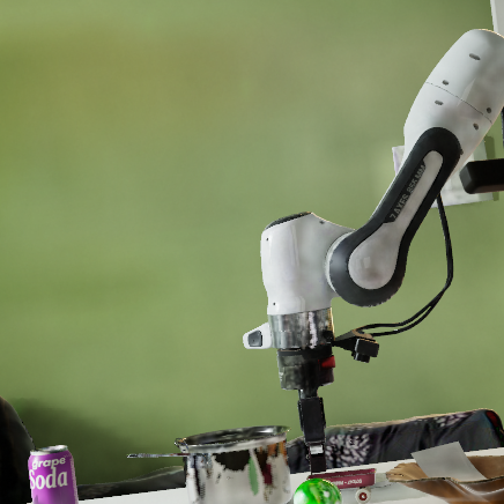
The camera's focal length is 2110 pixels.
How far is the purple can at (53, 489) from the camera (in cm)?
309.5
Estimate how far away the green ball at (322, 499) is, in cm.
290.1
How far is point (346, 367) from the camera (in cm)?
394.7
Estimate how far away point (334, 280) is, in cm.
277.6
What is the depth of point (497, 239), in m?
3.937
